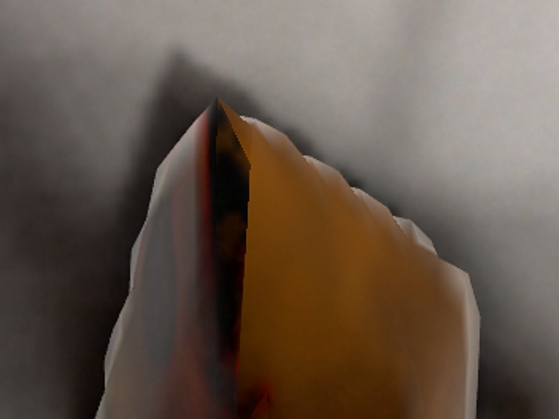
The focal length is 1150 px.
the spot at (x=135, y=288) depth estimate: 10.0 centimetres
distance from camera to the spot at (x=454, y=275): 10.1 centimetres
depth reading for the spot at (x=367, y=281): 8.9 centimetres
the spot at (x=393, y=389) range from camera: 8.7 centimetres
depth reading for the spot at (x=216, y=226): 8.1 centimetres
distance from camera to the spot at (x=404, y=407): 8.9 centimetres
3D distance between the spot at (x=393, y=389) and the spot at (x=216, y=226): 1.9 centimetres
